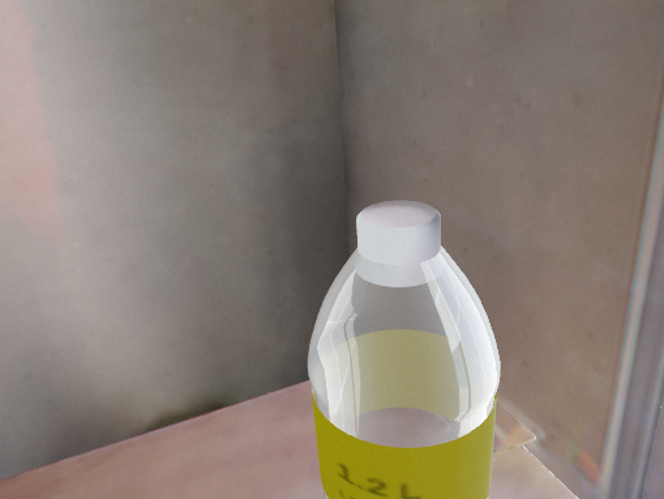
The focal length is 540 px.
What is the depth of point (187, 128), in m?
1.039
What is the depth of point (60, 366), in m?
1.100
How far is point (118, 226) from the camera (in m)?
1.051
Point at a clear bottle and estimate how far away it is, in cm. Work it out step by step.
Position in the image: (429, 345)
Opposite edges: (308, 372), (499, 372)
Size in the image = 499 - 308 = 191 px
Real size ≈ 7.0 cm
Distance from the camera = focal length · real size / size in the image = 540 · 7.0 / 191 = 19.8 cm
